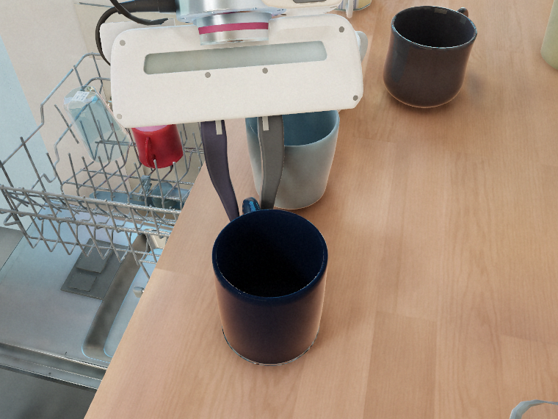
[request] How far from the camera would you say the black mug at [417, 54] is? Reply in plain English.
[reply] The distance between the camera and the black mug at [417, 54] comes out to 0.611 m.
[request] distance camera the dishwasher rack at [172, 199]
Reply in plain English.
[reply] The dishwasher rack at [172, 199] is at a depth of 0.971 m.
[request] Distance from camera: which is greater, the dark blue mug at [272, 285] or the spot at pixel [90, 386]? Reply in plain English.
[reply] For the dark blue mug at [272, 285] versus the spot at pixel [90, 386], the deeper object is the spot at pixel [90, 386].
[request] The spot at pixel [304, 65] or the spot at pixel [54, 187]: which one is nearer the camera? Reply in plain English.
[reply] In the depth comparison of the spot at pixel [304, 65] and the spot at pixel [54, 187], the closer one is the spot at pixel [304, 65].
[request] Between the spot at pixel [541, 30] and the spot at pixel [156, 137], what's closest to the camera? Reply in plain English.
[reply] Between the spot at pixel [541, 30] and the spot at pixel [156, 137], the one closer to the camera is the spot at pixel [541, 30].
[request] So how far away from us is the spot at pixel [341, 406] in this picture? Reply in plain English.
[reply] Judging by eye, the spot at pixel [341, 406] is 0.419 m from the camera.
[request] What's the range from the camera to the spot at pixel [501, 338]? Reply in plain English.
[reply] Seen from the camera, the spot at pixel [501, 338] lies at a depth of 0.459 m.
